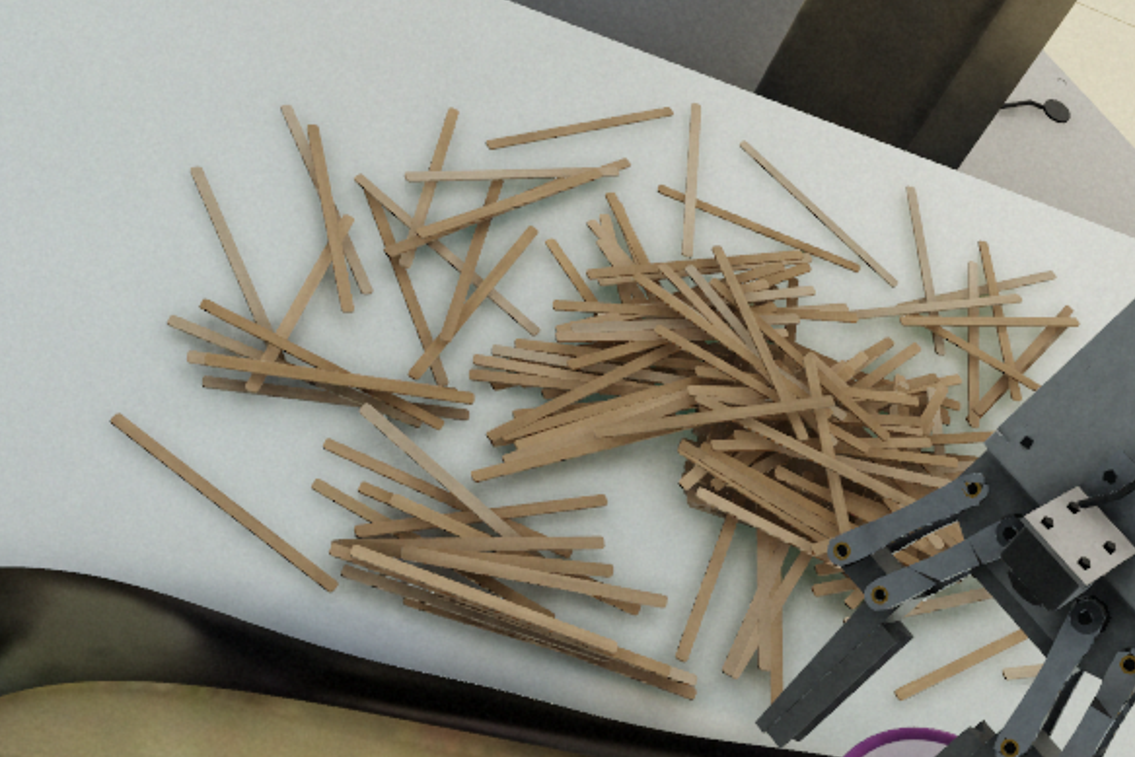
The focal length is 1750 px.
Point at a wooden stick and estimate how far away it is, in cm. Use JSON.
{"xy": [390, 561], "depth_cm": 66.0}
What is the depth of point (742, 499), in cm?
74.8
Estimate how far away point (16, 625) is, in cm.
58.0
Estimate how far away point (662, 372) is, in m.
0.779
